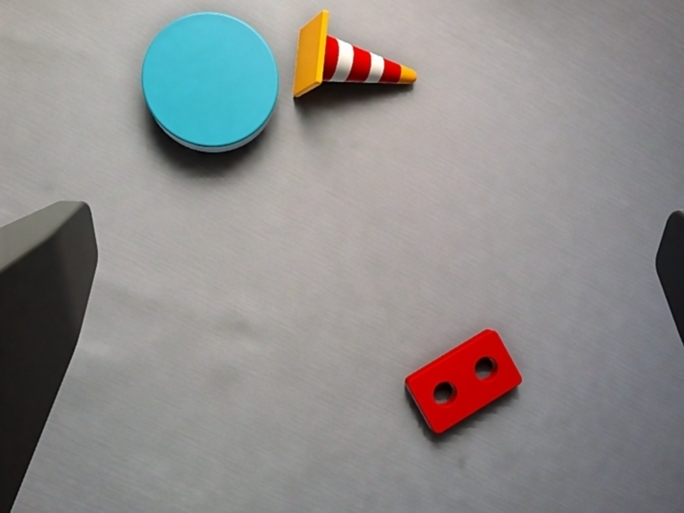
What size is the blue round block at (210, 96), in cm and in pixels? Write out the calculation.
Physical span ≈ 5.3 cm
Edges: (210, 12), (210, 152)
Span in pixels = 152 − 12 = 140 px
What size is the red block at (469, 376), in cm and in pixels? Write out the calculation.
Physical span ≈ 4.3 cm
Edges: (418, 407), (508, 353)
Span in pixels = √((508 − 418)² + (407 − 353)²) = 105 px
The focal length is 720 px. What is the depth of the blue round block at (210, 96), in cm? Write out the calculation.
Distance = focal length × physical span / span in pixels = 720 × 5.3 / 140 = 27.3 cm
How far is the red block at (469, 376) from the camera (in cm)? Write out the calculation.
Distance = focal length × physical span / span in pixels = 720 × 4.3 / 105 = 29.5 cm
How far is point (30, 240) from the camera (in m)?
0.088
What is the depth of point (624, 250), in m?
0.310
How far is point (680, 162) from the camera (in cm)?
31.4
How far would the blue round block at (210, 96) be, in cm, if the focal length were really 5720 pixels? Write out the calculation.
Distance = focal length × physical span / span in pixels = 5720 × 5.3 / 140 = 216.5 cm
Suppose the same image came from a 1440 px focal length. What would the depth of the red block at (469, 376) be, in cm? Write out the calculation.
Distance = focal length × physical span / span in pixels = 1440 × 4.3 / 105 = 59.0 cm
